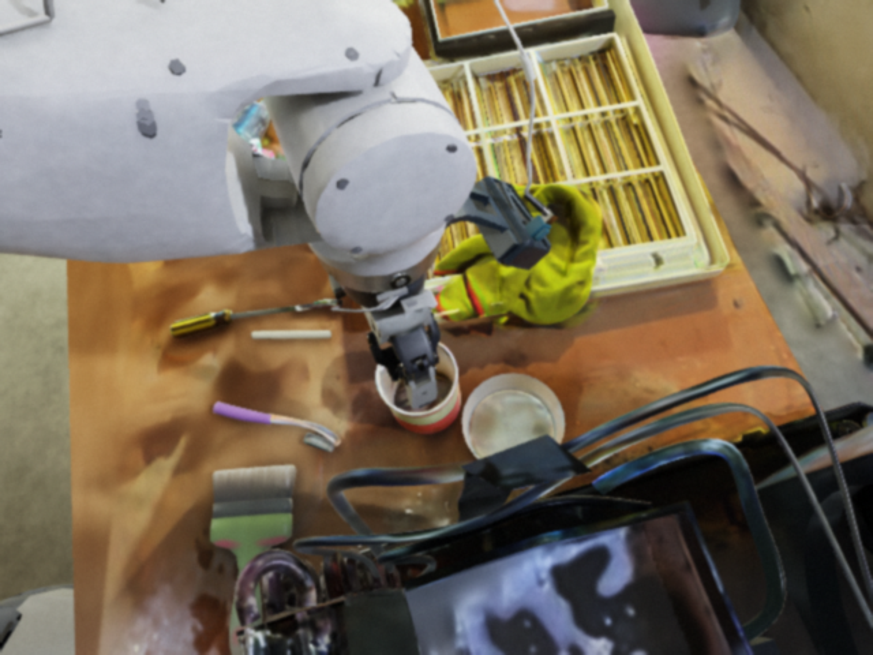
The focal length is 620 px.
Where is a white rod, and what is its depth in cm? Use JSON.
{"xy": [266, 333], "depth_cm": 68.0}
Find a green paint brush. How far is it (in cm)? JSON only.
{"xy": [246, 524], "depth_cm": 58.9}
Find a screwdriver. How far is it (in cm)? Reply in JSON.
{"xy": [210, 322], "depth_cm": 68.5}
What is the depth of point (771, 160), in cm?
157.6
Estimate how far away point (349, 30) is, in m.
0.230
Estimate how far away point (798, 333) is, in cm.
139.6
